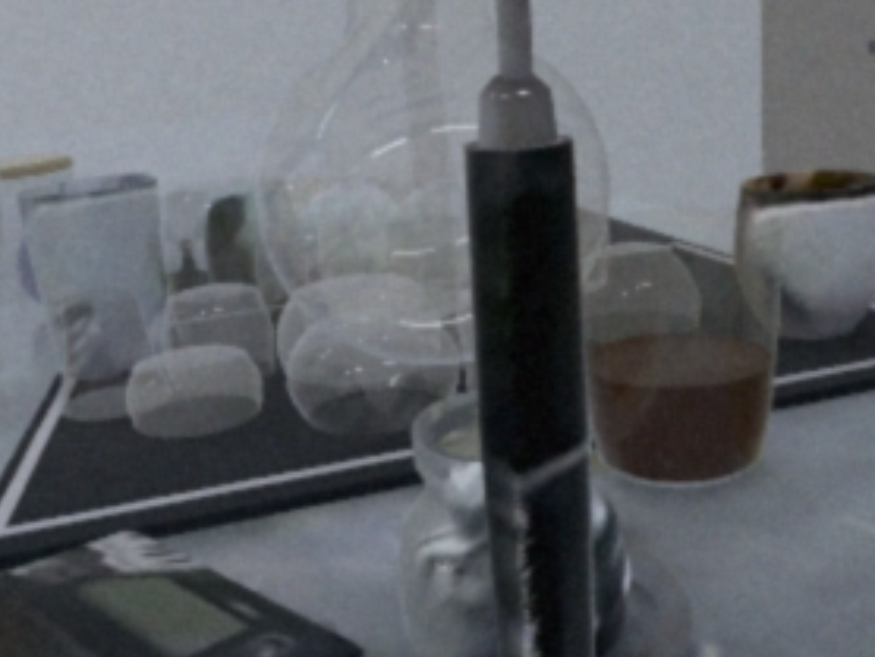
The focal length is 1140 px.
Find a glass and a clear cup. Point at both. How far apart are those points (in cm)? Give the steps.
Glass: at (174, 403), depth ≈ 48.7 cm
Clear cup: at (105, 366), depth ≈ 52.5 cm
Offset across the image ≈ 4.3 cm
Depth offset = 52.5 - 48.7 = 3.8 cm
Straight-line distance = sqrt(offset across the image^2 + depth offset^2) = sqrt(4.3^2 + 3.8^2) = 5.7 cm
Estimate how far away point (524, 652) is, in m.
0.264
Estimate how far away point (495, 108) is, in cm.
23.1
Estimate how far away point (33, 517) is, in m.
0.423
